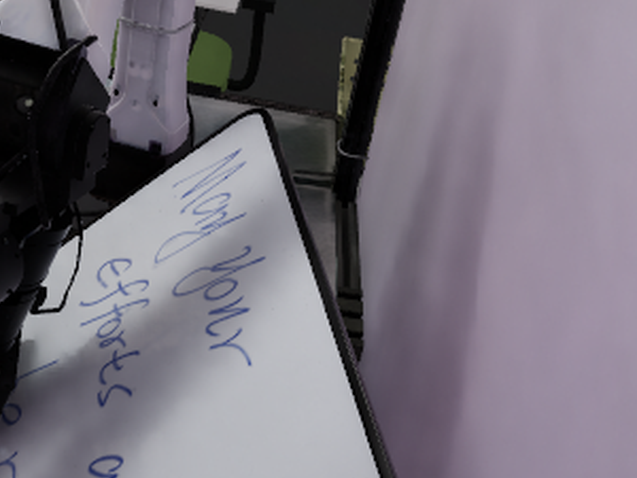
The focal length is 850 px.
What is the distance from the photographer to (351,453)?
37.0cm

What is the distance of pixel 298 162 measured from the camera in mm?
1083

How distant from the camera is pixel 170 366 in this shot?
492mm

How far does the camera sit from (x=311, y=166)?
107.9 centimetres

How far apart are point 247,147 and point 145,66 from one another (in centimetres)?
11.2

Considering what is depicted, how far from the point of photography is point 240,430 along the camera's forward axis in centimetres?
42.1

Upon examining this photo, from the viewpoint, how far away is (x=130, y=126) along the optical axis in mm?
685

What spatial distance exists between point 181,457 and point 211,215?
0.650 feet

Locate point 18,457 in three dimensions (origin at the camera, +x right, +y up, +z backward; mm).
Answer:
(-186, -135, -522)

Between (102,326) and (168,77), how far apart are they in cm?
21.1

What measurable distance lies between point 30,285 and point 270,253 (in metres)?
0.15

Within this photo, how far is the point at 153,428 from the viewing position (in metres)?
0.46

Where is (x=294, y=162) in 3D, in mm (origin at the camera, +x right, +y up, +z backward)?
(-32, 97, -1080)

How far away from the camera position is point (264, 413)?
0.42 metres

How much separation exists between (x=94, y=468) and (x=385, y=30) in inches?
24.34

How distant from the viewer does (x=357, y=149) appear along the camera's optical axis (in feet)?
3.29

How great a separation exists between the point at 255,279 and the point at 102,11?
18.2cm

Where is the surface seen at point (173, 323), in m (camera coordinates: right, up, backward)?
(-0.090, -0.052, -0.520)
